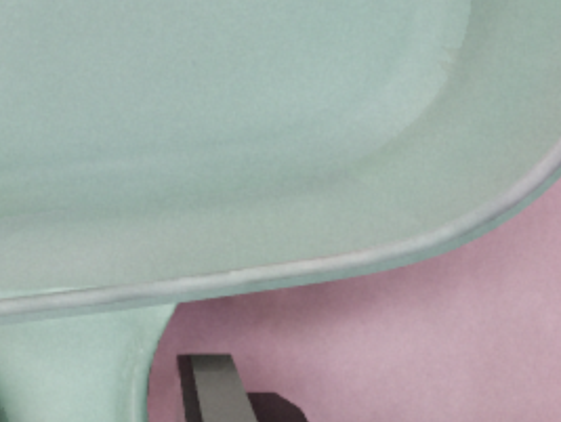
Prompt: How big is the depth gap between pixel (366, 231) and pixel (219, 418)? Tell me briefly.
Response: 20mm, approximately.

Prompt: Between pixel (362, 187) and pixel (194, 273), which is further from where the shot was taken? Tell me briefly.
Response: Farther: pixel (362, 187)

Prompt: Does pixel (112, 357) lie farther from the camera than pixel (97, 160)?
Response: no

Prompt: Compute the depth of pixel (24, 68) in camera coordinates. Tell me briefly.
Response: About 96mm.

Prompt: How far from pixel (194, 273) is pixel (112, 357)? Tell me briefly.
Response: Looks like 14mm.

